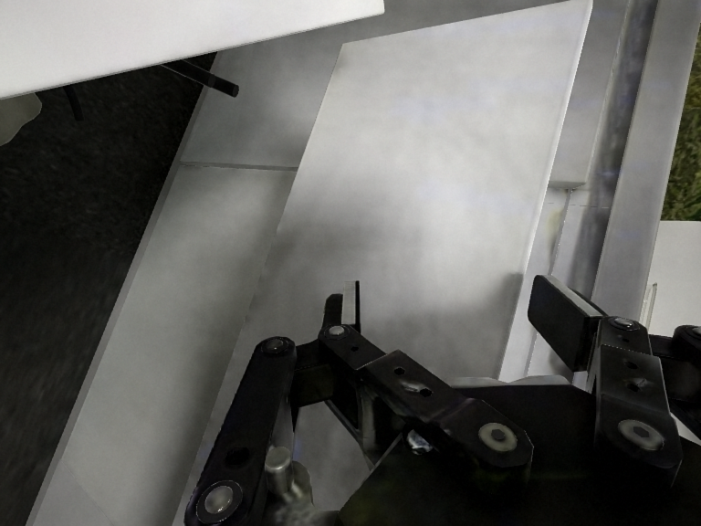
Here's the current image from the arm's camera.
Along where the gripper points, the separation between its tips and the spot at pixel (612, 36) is 11.5 in.
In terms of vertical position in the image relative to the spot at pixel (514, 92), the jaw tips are further down.
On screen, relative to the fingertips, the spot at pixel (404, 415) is lower.
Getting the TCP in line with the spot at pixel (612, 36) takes 9.1 in to the right and 5.9 in up.
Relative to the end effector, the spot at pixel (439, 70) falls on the right.
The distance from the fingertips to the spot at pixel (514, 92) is 4.4 in.
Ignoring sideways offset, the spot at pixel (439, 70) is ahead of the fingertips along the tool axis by 3.8 in.
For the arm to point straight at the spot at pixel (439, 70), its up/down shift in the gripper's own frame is 3.9 in up.
